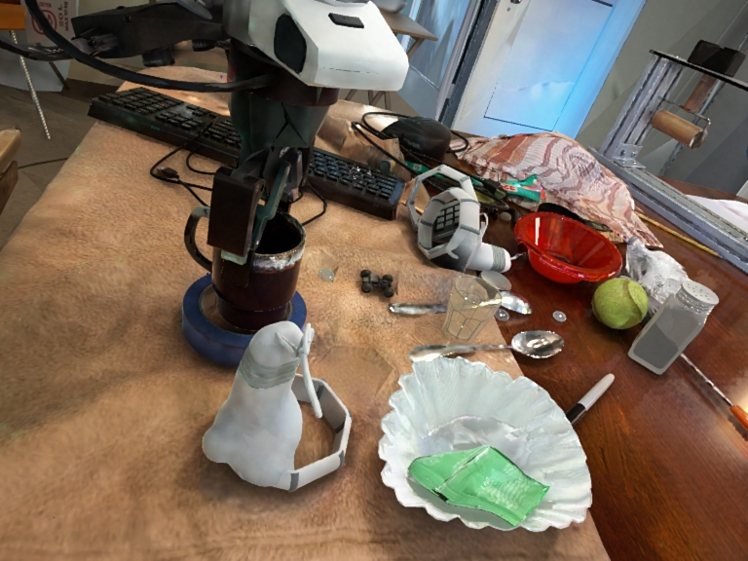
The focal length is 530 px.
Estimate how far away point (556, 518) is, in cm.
36.0
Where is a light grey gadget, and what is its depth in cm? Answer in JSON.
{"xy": [265, 438], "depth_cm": 34.0}
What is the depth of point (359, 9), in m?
0.308
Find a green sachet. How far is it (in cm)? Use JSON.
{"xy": [491, 468], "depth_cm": 39.7}
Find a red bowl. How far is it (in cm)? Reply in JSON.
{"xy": [554, 241], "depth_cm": 78.0}
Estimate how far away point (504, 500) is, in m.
0.360
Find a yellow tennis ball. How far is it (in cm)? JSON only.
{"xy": [612, 303], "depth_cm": 63.7}
